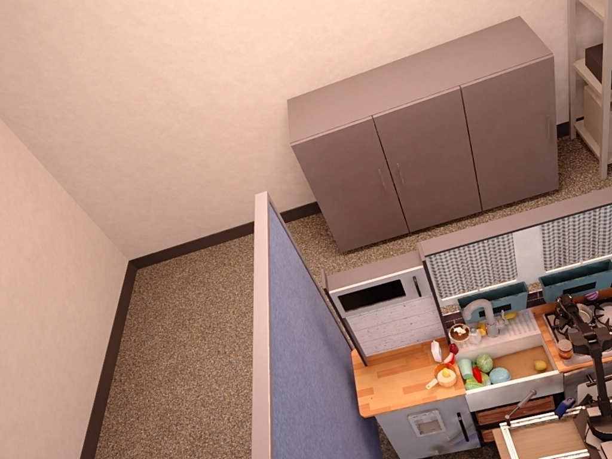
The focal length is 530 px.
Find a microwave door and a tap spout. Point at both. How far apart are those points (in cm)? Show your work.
Microwave door: at (398, 288), depth ≈ 178.0 cm
Tap spout: at (489, 311), depth ≈ 189.1 cm
Gap in the image plane ≈ 35.6 cm
Depth gap = 189.1 - 178.0 = 11.1 cm
Distance = sqrt(gap in the image plane^2 + depth gap^2) = sqrt(35.6^2 + 11.1^2) = 37.3 cm
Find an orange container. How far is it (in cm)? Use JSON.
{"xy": [450, 381], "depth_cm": 193.4}
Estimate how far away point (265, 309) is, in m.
1.387
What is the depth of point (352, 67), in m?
2.917
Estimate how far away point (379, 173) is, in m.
2.832
